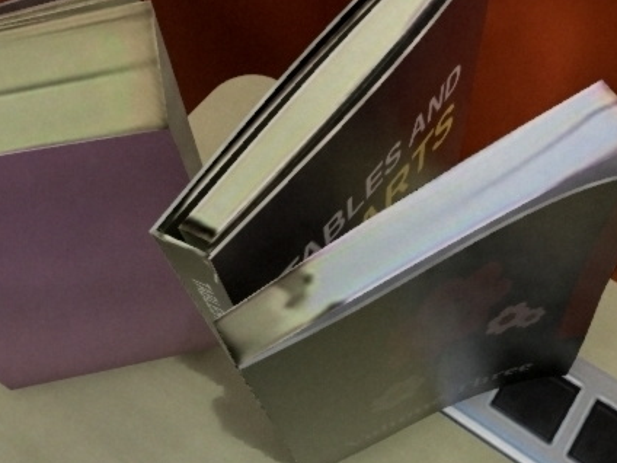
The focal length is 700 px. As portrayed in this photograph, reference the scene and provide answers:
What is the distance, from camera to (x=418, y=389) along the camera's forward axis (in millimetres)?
307

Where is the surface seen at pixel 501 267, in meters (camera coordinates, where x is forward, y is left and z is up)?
(0.226, -0.064, -0.012)

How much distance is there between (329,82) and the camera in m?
0.208

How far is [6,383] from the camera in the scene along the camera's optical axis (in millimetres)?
387

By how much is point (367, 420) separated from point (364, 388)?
5.3 cm

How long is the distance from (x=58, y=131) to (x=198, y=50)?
0.334 meters

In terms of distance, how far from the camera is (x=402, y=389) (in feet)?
0.959

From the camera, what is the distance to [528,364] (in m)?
0.344

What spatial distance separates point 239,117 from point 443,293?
10.83 inches

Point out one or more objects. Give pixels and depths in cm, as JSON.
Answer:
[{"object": "black book", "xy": [556, 204], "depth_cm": 20.2}, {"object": "silver socket strip", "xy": [584, 422], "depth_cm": 35.7}]

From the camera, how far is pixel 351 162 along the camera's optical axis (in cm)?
22.1

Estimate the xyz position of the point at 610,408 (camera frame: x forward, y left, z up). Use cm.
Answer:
(35.9, -16.1, -9.4)

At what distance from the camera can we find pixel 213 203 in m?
0.194

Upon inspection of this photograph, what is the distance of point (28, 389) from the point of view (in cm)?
39.6
